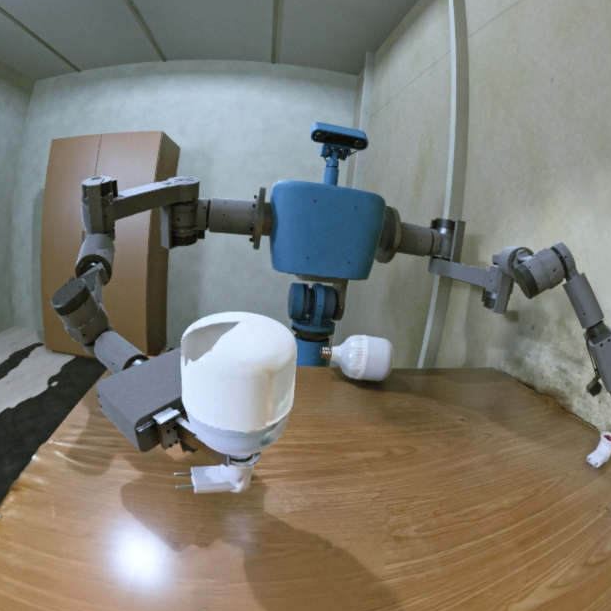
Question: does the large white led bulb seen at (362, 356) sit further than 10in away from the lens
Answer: Yes.

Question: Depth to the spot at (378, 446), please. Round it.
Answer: 18in.

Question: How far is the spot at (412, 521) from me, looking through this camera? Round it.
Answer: 12in.

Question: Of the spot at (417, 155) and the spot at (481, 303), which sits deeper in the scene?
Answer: The spot at (417, 155).

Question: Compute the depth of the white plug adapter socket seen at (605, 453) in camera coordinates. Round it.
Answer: 14in.

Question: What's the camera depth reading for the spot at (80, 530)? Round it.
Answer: 8in.

